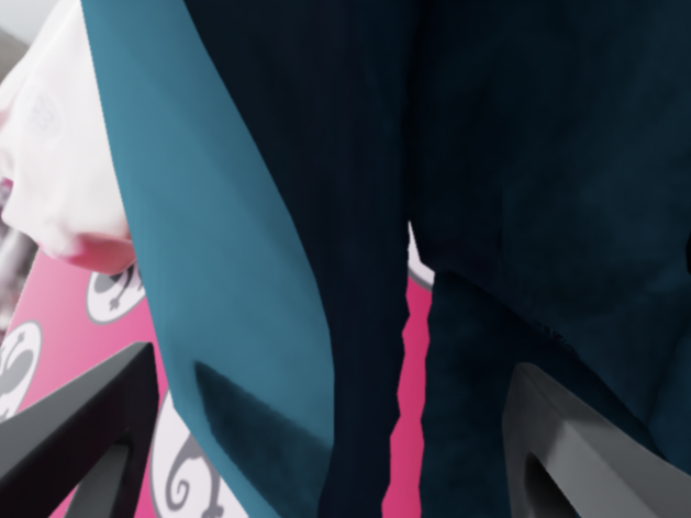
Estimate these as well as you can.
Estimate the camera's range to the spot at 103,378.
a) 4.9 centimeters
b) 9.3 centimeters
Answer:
b
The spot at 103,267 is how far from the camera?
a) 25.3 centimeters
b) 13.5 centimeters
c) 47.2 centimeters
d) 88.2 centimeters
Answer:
c
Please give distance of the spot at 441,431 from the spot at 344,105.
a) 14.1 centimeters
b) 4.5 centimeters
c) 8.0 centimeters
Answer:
a
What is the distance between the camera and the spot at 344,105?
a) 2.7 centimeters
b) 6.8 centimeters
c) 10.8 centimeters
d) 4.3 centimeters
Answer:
c
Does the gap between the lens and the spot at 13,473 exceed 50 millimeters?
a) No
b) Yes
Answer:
b
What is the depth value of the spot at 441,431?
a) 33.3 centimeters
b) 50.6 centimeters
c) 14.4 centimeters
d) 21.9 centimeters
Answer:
d
